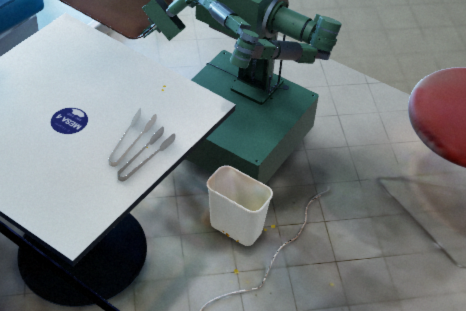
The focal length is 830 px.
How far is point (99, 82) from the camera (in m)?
2.895
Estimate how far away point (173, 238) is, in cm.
333.4
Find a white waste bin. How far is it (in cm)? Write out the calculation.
Pixel: (230, 183)
Endpoints: (208, 189), (264, 220)
Span in the image = √((264 − 208)² + (220 − 189)²) = 64 px
Physical span ≈ 26.1 cm
Depth = focal length × physical span ÷ span in the image = 830 × 26.1 ÷ 64 = 338.5 cm
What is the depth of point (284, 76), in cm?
409.2
